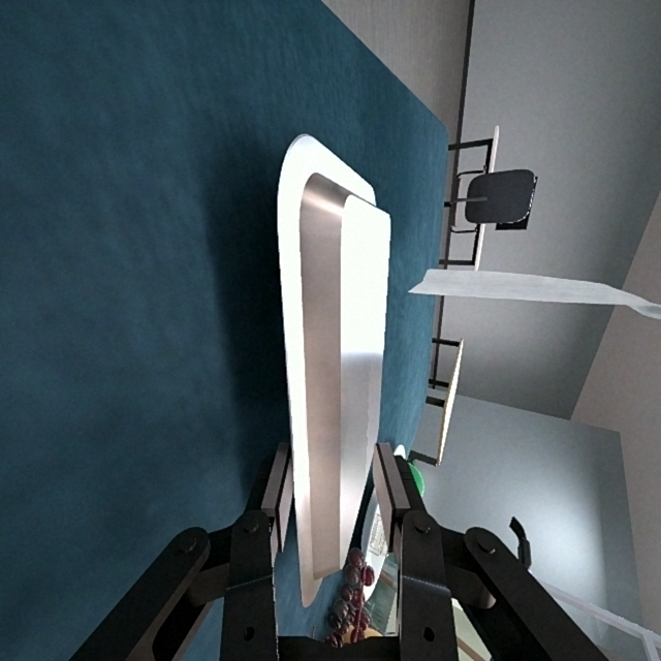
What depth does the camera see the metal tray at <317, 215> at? 10.4 cm
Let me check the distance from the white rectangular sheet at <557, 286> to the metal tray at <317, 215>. 24.5 cm
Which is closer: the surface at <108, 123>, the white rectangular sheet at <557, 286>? the surface at <108, 123>
